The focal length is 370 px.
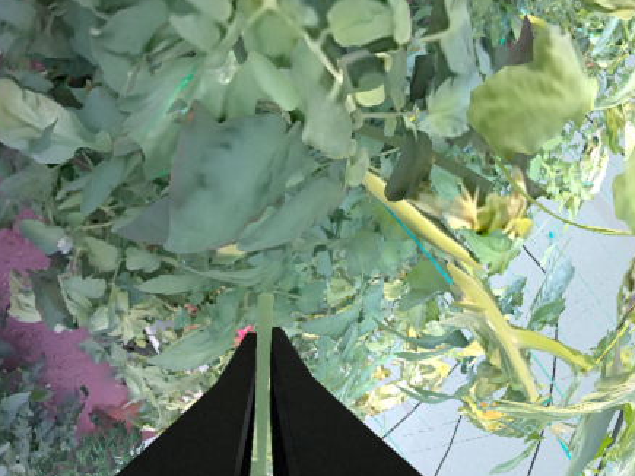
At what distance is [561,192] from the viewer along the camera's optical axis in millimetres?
544

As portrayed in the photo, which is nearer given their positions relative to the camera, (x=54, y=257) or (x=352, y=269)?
(x=352, y=269)

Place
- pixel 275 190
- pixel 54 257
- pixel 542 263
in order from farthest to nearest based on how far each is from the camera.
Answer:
pixel 542 263
pixel 54 257
pixel 275 190

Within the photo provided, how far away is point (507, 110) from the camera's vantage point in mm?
144

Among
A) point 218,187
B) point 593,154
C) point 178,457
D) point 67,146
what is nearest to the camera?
point 178,457

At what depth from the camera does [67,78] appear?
1.356 feet

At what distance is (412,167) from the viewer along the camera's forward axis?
259mm

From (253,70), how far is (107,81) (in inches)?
6.41

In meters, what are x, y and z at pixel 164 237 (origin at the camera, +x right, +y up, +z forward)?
(-0.092, 0.001, 0.210)

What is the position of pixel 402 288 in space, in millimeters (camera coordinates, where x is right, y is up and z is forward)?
(219, -126, 927)

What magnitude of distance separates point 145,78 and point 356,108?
0.187 m

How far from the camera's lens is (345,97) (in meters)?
0.240

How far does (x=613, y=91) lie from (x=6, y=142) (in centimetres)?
78.6

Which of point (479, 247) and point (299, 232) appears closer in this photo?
point (299, 232)

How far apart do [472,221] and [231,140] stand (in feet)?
0.581

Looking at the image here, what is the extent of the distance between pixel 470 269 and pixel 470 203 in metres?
0.603

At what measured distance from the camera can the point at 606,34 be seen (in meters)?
0.295

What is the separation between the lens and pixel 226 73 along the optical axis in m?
0.219

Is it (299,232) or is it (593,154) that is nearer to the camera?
(299,232)

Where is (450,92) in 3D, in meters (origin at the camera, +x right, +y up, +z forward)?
(0.095, 0.101, 0.235)

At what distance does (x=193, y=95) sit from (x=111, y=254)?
40.7 centimetres

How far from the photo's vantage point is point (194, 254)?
2.158ft

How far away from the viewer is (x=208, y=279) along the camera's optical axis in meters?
0.462
